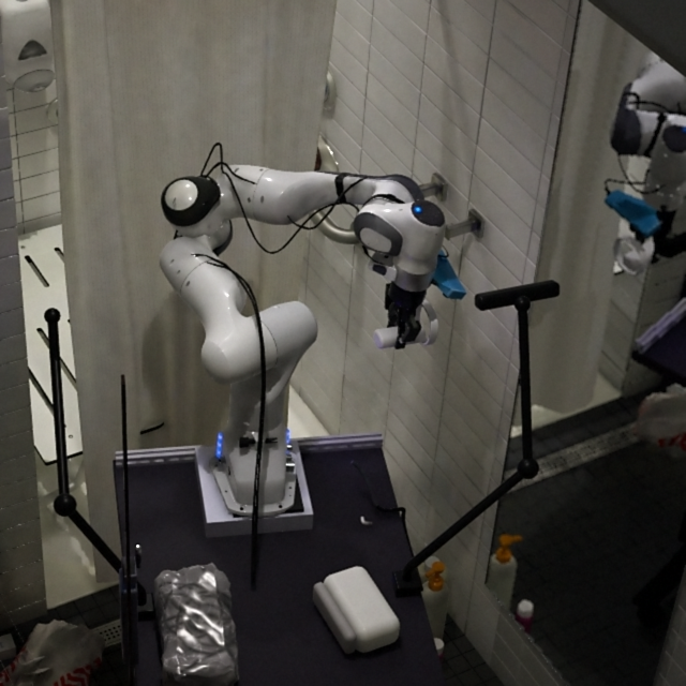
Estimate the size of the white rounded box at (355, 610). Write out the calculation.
True size ≈ 17.3 cm
Edge pixels: (333, 574), (378, 647)
Size in the image = √((378 - 333)² + (647 - 574)²) = 86 px
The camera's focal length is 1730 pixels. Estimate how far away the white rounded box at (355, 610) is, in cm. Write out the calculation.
Distance from the camera = focal length × true size / size in the image = 1730 × 17.3 / 86 = 348.0 cm
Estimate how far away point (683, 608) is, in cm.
356.4
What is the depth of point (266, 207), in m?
3.48
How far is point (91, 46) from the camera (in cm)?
349.7
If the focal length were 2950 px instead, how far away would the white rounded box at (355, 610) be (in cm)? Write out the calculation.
Distance from the camera = focal length × true size / size in the image = 2950 × 17.3 / 86 = 593.4 cm
